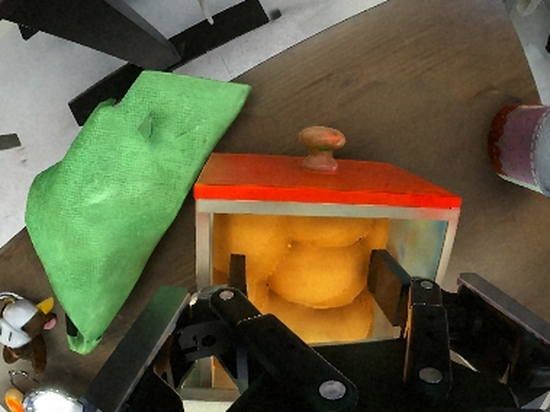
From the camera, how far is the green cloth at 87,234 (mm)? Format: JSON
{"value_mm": 199}
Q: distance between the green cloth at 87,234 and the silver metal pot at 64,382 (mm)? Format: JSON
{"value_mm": 164}
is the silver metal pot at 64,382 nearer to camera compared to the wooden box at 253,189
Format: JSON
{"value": false}
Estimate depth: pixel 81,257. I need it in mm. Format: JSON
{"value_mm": 202}
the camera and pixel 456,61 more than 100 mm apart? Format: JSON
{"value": true}
